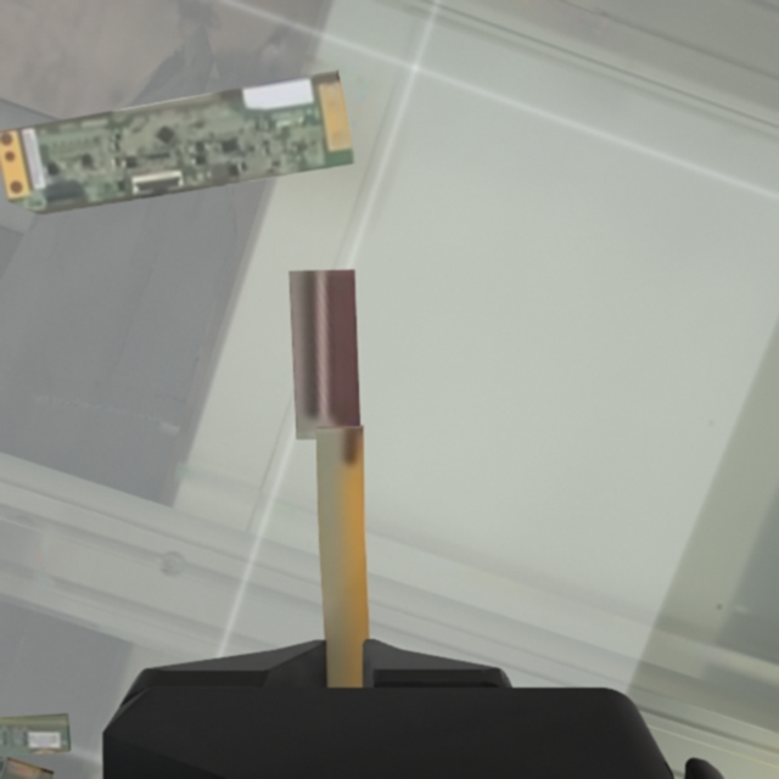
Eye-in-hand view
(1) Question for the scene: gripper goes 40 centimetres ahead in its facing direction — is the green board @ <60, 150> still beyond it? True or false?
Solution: false
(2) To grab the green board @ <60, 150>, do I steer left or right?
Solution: left
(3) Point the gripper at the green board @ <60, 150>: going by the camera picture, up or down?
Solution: up
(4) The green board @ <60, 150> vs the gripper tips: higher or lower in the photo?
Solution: higher
